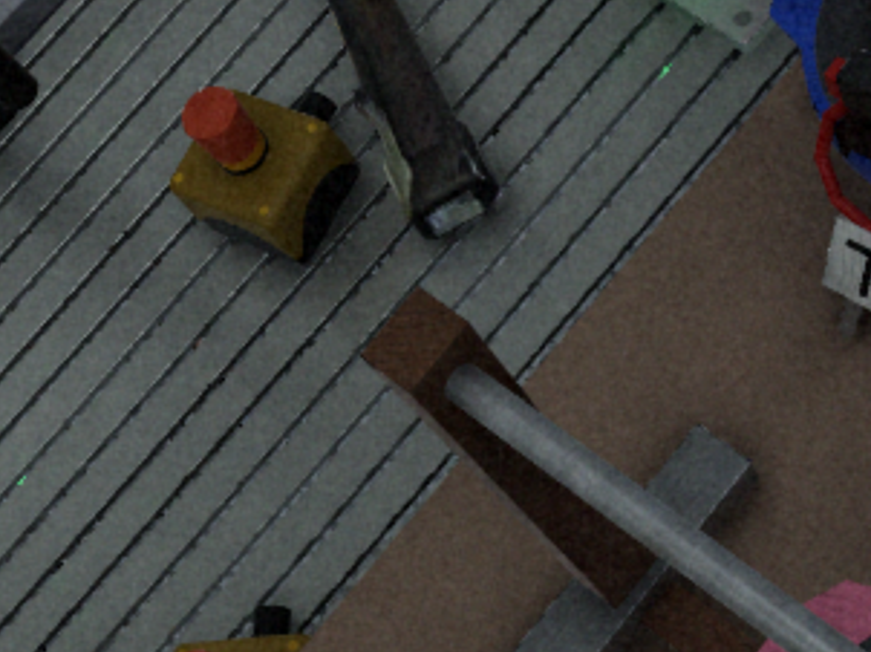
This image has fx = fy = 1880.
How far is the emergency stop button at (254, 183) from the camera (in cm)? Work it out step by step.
Real size ≈ 8.4 cm
Opposite edges: (233, 236), (285, 107)
Apparent size = √((285 − 233)² + (236 − 107)²) = 139 px
Depth = focal length × real size ÷ apparent size = 1880 × 8.4 ÷ 139 = 113.6 cm
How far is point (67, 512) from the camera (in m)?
1.092
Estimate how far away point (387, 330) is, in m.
0.607
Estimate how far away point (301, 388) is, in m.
1.082
